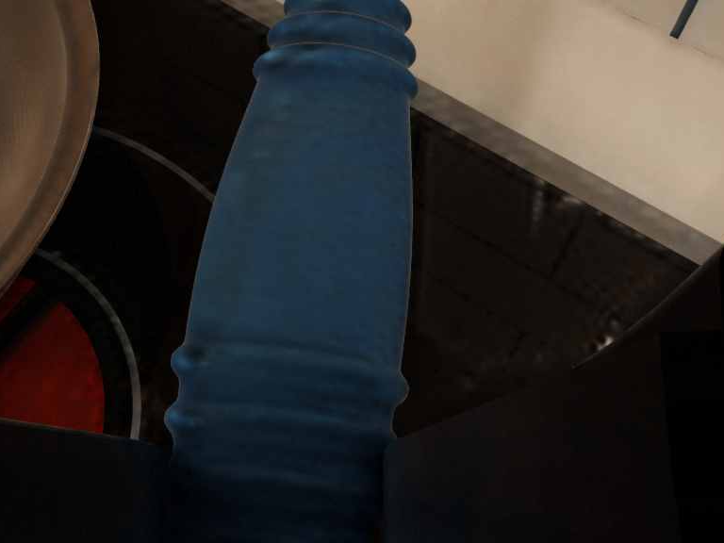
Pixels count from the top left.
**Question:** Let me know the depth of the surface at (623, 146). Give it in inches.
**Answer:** 6.1 inches.

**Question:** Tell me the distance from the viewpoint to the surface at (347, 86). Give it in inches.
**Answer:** 3.8 inches.

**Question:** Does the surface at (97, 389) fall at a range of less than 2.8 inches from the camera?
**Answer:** No.

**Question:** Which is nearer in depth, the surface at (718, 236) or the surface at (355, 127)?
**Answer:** The surface at (355, 127).

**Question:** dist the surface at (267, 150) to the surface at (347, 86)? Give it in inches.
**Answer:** 0.5 inches.

